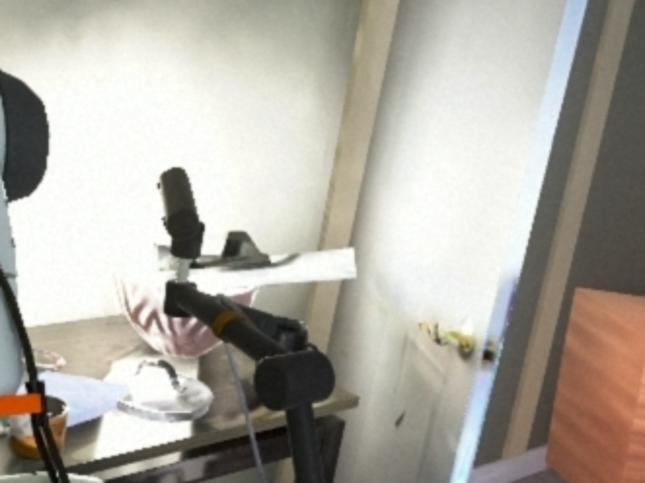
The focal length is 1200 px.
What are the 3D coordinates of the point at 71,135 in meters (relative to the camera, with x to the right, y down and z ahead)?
(-0.465, -0.197, 2.196)

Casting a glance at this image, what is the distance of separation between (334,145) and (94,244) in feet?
2.194

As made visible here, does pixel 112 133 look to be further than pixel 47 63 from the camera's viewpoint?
Yes

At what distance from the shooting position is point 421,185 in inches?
95.23

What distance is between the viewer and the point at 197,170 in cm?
245.5

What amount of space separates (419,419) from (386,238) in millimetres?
423

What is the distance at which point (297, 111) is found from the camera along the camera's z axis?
261.5cm

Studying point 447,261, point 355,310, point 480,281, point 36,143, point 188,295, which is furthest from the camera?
point 355,310

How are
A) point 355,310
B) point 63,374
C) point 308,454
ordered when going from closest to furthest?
point 308,454, point 63,374, point 355,310

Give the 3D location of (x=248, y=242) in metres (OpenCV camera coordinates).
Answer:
(-0.142, 0.002, 2.312)

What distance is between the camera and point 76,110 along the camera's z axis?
2.188 metres

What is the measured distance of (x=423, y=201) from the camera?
240.2cm

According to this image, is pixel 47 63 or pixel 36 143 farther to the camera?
pixel 47 63

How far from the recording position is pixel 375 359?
8.479 ft

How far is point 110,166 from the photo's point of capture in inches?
89.98

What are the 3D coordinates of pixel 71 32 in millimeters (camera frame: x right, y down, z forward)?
(-451, -377, 2126)

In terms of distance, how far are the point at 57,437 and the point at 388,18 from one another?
1349 mm

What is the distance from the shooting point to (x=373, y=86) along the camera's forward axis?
274.2 cm

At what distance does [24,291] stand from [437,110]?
874 mm

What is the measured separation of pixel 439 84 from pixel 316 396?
1.434 meters

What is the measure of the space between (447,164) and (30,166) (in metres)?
1.473

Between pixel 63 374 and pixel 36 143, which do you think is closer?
pixel 36 143

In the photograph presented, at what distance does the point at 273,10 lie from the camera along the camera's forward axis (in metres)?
2.472
